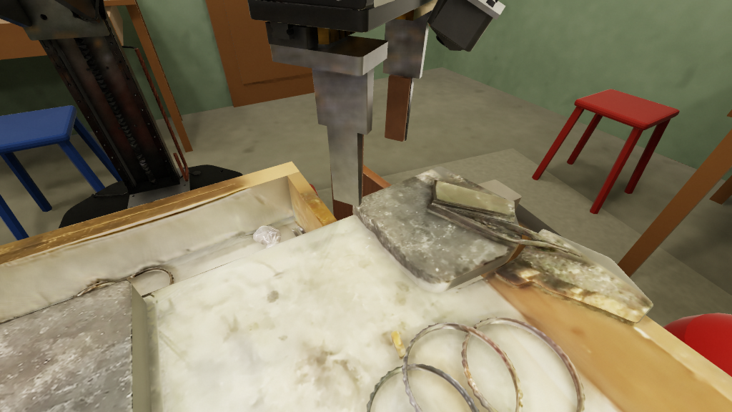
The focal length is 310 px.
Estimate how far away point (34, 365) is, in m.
0.164
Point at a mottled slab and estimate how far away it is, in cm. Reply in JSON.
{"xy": [600, 282], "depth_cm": 23.0}
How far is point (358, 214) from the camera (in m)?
0.284
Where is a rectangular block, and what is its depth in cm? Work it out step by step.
Pixel: (479, 204)
Endpoints: (432, 189), (514, 210)
Span in the image = √((514 - 432)² + (210 - 189)²) = 85 px
Physical span ≈ 7.2 cm
Depth = focal length · physical span / span in the image = 310 · 7.2 / 85 = 26.3 cm
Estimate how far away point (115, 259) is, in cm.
37.7
